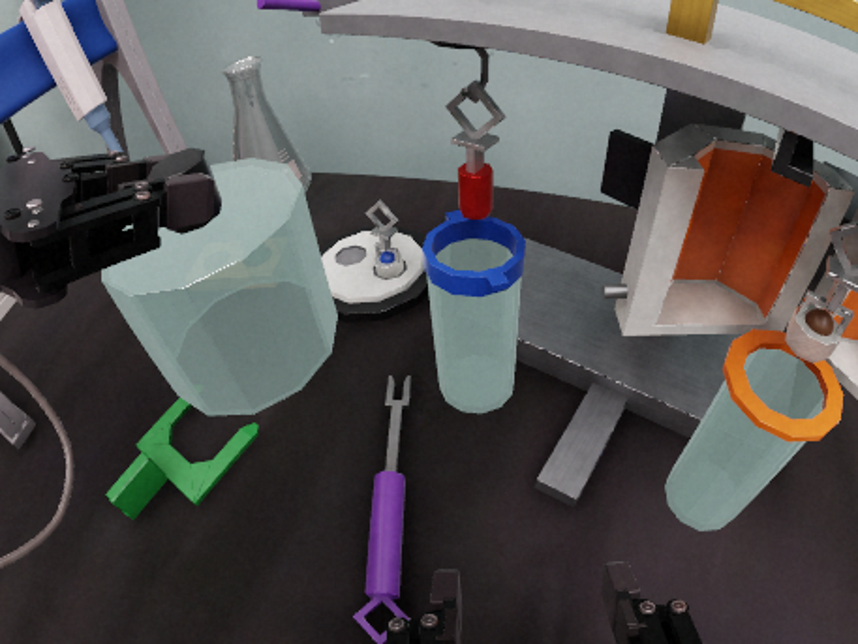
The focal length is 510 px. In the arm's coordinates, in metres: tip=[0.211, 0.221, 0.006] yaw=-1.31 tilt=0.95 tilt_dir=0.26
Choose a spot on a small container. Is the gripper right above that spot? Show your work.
Small container: pixel (815, 346)
Spot straight below the gripper: (520, 622)
Gap right in the image: about 0.104 m
Gap up in the image: about 0.057 m
Image right, in the arm's axes = (cos(yaw), sin(yaw)) = (cos(-1.31), sin(-1.31)) = (0.258, -0.966)
Image up, in the arm's axes = (-sin(yaw), cos(yaw)) = (0.966, 0.258)
Move = gap right * image right + gap up * image up = 0.104 * (0.258, -0.966) + 0.057 * (0.966, 0.258) = (0.082, -0.086) m
Target = tip + move = (0.211, 0.221) + (0.082, -0.086) = (0.293, 0.135) m
Distance to move = sqrt(0.082^2 + (-0.086)^2) = 0.119 m
Lined up (within 0.02 m)? 0.119 >= 0.02, so no
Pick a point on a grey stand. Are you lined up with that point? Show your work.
Grey stand: pixel (721, 213)
Spot straight below the gripper: (520, 622)
Gap right in the image: about 0.088 m
Gap up in the image: about 0.127 m
Image right, in the arm's axes = (cos(yaw), sin(yaw)) = (cos(-1.31), sin(-1.31)) = (0.258, -0.966)
Image up, in the arm's axes = (-sin(yaw), cos(yaw)) = (0.966, 0.258)
Move = gap right * image right + gap up * image up = 0.088 * (0.258, -0.966) + 0.127 * (0.966, 0.258) = (0.145, -0.052) m
Target = tip + move = (0.211, 0.221) + (0.145, -0.052) = (0.356, 0.169) m
Distance to move = sqrt(0.145^2 + (-0.052)^2) = 0.154 m
Lined up (within 0.02 m)? 0.154 >= 0.02, so no
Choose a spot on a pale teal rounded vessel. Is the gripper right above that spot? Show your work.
Pale teal rounded vessel: pixel (239, 340)
Spot straight below the gripper: (520, 622)
Gap right in the image: about -0.111 m
Gap up in the image: about 0.079 m
Image right, in the arm's axes = (cos(yaw), sin(yaw)) = (cos(-1.31), sin(-1.31)) = (0.258, -0.966)
Image up, in the arm's axes = (-sin(yaw), cos(yaw)) = (0.966, 0.258)
Move = gap right * image right + gap up * image up = -0.111 * (0.258, -0.966) + 0.079 * (0.966, 0.258) = (0.048, 0.128) m
Target = tip + move = (0.211, 0.221) + (0.048, 0.128) = (0.259, 0.349) m
Distance to move = sqrt(0.048^2 + 0.128^2) = 0.137 m
Lined up (within 0.02 m)? 0.137 >= 0.02, so no
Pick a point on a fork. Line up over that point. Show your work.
Fork: pixel (380, 539)
Spot straight below the gripper: (520, 622)
Gap right in the image: about -0.068 m
Gap up in the image: about 0.039 m
Image right, in the arm's axes = (cos(yaw), sin(yaw)) = (cos(-1.31), sin(-1.31)) = (0.258, -0.966)
Image up, in the arm's axes = (-sin(yaw), cos(yaw)) = (0.966, 0.258)
Move = gap right * image right + gap up * image up = -0.068 * (0.258, -0.966) + 0.039 * (0.966, 0.258) = (0.020, 0.076) m
Target = tip + move = (0.211, 0.221) + (0.020, 0.076) = (0.231, 0.297) m
Distance to move = sqrt(0.020^2 + 0.076^2) = 0.079 m
Lined up to begin with (within 0.02 m)? 0.079 >= 0.02, so no
